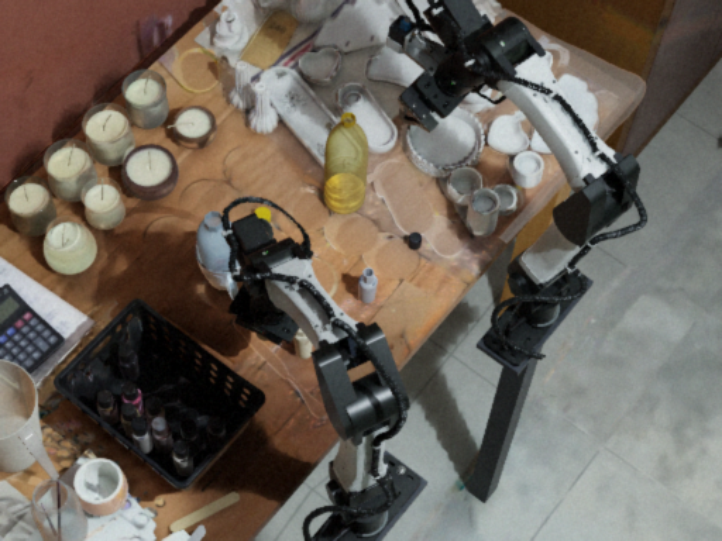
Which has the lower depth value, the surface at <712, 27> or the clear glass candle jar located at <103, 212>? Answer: the clear glass candle jar located at <103, 212>
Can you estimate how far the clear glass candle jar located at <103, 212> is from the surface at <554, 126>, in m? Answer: about 0.79 metres
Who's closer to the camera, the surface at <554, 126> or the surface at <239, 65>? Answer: the surface at <554, 126>
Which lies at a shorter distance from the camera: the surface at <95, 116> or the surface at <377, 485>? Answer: the surface at <377, 485>
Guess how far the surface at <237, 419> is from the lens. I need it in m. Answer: about 2.23 metres
